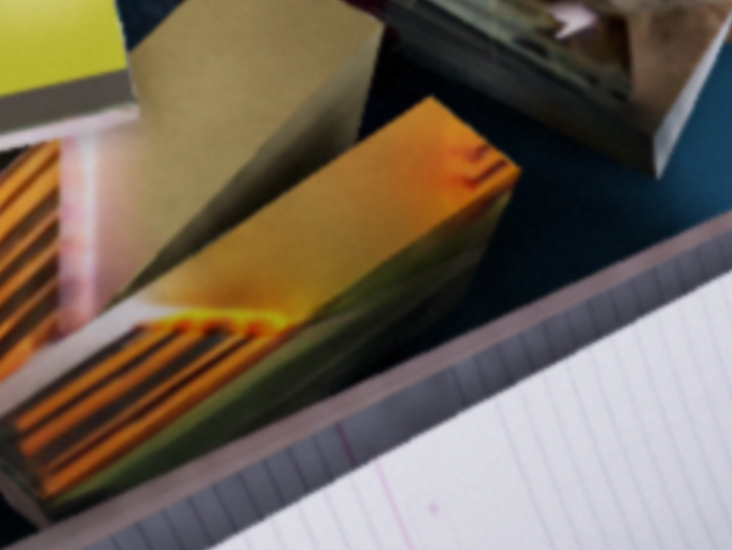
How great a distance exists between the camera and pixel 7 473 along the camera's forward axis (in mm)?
420

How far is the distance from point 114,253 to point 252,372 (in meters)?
0.069

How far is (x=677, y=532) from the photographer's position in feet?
1.220

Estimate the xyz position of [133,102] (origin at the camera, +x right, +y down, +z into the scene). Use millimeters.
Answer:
(-87, -64, 459)

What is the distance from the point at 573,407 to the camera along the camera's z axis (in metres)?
0.355

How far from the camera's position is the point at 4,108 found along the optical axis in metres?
0.452

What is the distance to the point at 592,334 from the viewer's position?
15.42 inches

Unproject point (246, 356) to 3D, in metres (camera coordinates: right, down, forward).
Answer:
(-0.044, 0.030, 0.448)

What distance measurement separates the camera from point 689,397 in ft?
1.220

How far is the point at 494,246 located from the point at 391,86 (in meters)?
0.107

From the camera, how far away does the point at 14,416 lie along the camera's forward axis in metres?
0.427

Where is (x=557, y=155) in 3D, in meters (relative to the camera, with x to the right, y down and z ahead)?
(0.102, -0.064, 0.678)

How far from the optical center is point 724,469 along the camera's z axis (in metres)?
0.378

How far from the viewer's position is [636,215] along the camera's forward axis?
670 millimetres
